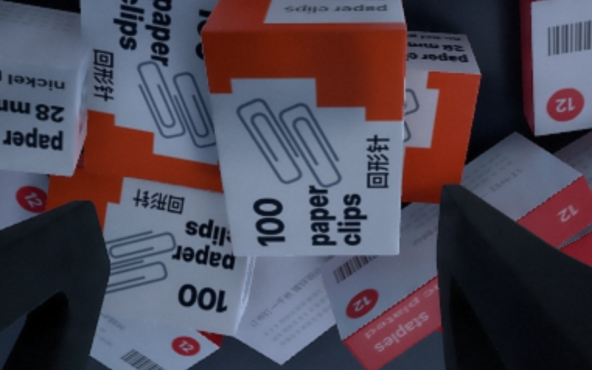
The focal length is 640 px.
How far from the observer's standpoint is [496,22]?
0.157m

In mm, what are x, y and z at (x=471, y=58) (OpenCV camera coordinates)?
(41, -30, 146)

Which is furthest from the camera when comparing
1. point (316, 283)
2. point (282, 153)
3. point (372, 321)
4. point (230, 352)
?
point (230, 352)

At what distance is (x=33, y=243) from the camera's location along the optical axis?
83 mm

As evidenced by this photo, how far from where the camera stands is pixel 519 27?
0.157m

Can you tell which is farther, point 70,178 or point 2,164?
point 70,178

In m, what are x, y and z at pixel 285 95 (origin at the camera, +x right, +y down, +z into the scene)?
(-0.002, -0.017, 0.119)

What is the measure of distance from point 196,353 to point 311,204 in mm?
104

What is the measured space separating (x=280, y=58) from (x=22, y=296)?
0.058 m

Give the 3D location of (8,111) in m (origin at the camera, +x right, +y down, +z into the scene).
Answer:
(-0.056, -0.015, 0.131)

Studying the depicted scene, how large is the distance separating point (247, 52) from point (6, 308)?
58 millimetres

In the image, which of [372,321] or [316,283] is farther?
[316,283]

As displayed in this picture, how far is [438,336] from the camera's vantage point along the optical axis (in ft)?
0.727

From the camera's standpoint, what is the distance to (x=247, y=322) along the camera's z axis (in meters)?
0.205

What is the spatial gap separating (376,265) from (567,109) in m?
0.062

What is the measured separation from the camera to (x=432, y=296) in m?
0.146

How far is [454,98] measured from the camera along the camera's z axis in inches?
5.61

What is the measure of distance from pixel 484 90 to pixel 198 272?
8.9 cm

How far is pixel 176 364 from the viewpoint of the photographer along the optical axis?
219mm

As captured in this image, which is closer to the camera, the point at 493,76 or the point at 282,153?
the point at 282,153

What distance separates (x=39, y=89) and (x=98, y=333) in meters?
0.107

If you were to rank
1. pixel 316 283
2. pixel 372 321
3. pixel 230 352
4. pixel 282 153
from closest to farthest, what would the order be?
pixel 282 153, pixel 372 321, pixel 316 283, pixel 230 352

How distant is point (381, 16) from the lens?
0.381 ft
